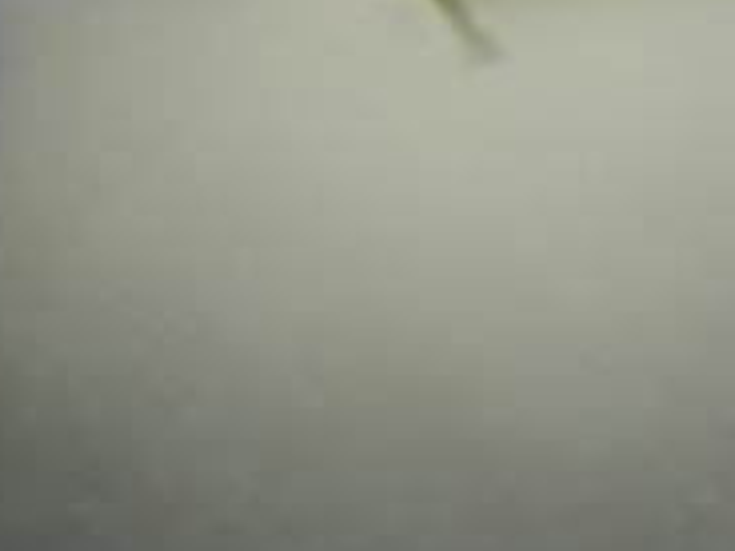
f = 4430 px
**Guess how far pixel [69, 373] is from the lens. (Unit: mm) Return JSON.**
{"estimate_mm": 615}

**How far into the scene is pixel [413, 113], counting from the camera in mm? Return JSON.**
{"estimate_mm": 653}

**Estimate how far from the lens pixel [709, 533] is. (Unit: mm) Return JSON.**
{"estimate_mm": 595}

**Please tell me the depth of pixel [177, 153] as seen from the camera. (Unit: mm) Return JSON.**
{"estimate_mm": 647}

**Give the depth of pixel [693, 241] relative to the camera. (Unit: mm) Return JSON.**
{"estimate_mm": 634}

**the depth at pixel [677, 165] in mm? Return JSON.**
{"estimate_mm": 645}

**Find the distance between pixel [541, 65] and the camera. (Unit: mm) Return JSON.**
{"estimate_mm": 660}

